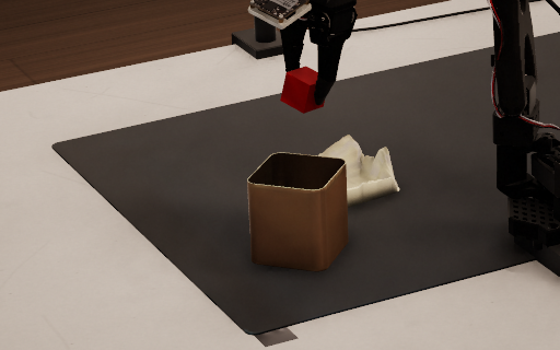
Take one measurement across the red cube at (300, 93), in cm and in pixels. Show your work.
True size ≈ 4.2 cm
Opposite edges: (295, 69), (305, 112)
Size in the image = sqrt((305 - 295)^2 + (112 - 69)^2) = 44 px
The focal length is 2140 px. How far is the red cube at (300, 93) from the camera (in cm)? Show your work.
Depth = focal length * true size / size in the image = 2140 * 4.2 / 44 = 204.3 cm
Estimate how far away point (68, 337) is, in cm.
183.9
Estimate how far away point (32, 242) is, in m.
2.016
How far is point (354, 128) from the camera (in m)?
2.232
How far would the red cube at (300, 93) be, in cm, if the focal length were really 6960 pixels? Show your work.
Depth = focal length * true size / size in the image = 6960 * 4.2 / 44 = 664.4 cm
